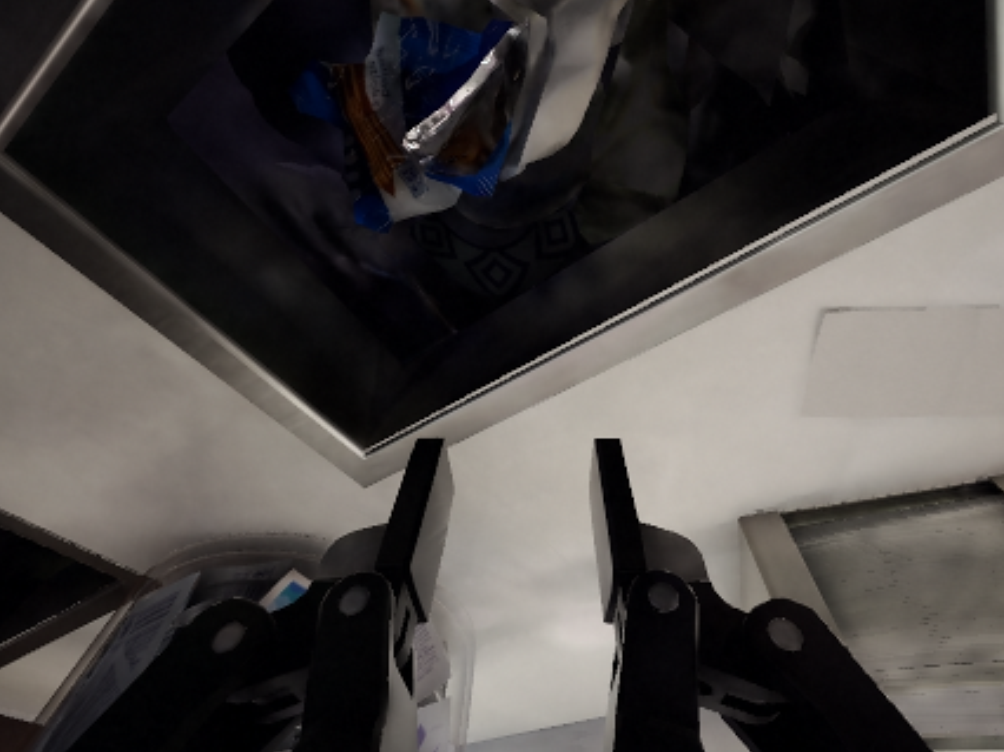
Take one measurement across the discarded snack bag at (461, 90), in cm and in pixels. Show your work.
Physical span ≈ 12.7 cm
Endpoints: (344, 152), (527, 56)
Apparent span = √((527 − 344)² + (152 − 56)²) = 207 px
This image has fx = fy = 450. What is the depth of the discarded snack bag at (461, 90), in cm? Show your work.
Distance = focal length × physical span / apparent span = 450 × 12.7 / 207 = 27.6 cm
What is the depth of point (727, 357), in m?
0.18
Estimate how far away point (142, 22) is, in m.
0.13
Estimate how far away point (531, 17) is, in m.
0.25
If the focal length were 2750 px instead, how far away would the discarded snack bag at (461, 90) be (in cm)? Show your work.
Distance = focal length × physical span / apparent span = 2750 × 12.7 / 207 = 168.7 cm
